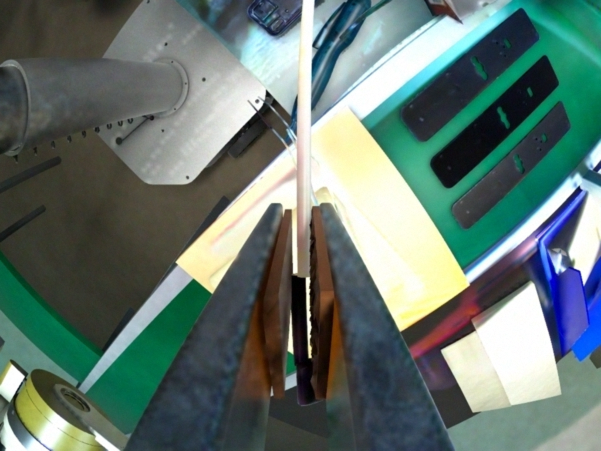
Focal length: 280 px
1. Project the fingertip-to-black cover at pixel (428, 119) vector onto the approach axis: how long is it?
380 mm.
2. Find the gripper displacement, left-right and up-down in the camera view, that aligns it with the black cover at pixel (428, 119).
Right by 210 mm; up by 64 mm.
